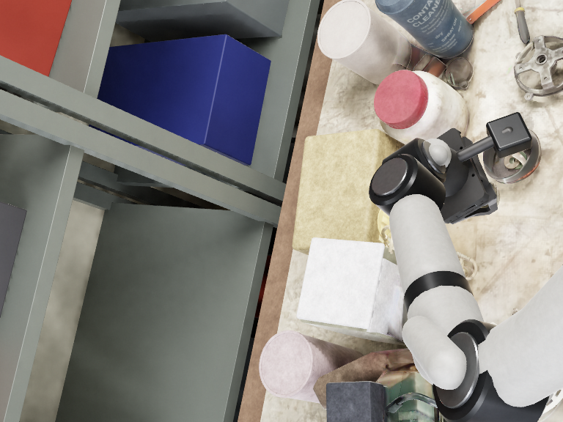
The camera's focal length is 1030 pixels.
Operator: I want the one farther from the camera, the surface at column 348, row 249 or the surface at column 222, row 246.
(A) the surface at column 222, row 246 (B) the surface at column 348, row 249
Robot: A
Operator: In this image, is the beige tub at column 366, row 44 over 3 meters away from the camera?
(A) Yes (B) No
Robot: B
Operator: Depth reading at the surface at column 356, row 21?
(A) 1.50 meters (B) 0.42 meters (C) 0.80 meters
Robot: A
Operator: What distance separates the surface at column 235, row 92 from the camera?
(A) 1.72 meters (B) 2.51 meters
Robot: A
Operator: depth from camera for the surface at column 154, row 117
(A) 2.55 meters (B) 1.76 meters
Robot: B
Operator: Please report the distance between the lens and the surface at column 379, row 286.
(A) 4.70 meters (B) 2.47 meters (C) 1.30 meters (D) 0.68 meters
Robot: C
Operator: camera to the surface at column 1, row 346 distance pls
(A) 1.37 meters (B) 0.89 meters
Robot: A
